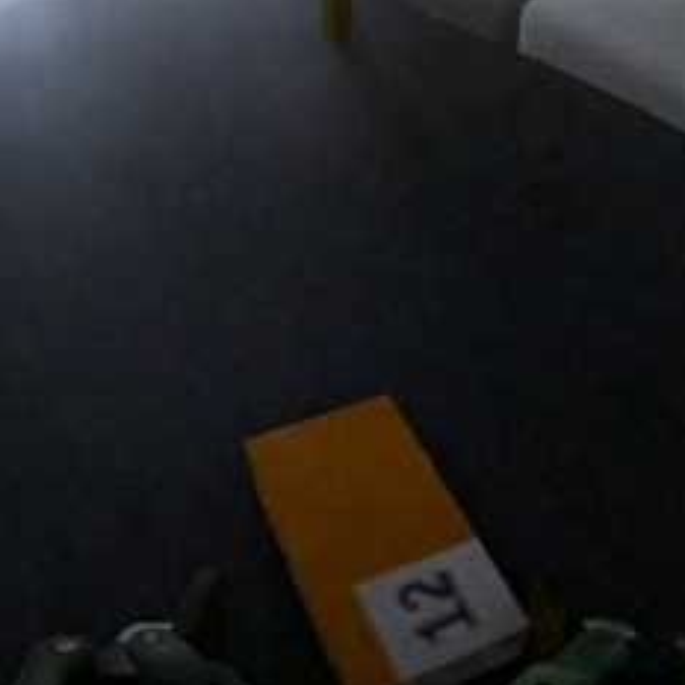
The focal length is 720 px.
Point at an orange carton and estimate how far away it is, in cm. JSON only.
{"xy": [394, 612], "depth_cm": 19.1}
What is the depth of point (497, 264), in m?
0.334
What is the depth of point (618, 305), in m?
0.314
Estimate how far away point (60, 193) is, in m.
0.392
